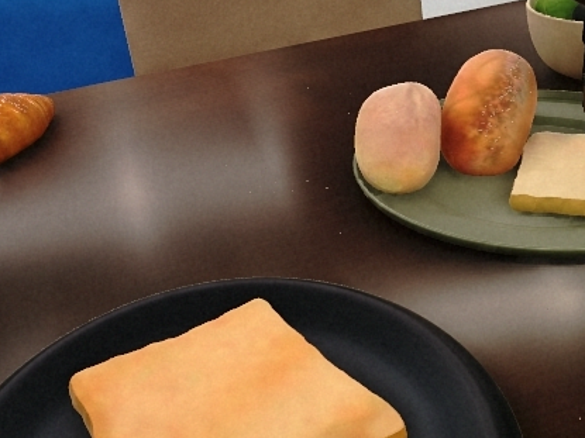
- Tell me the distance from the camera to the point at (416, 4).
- Approximately 1265 mm.
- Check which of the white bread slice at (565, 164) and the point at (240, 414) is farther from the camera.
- The white bread slice at (565, 164), it's more distant.
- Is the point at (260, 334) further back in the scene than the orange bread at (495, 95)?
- Nope
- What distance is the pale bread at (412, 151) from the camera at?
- Around 487 mm.
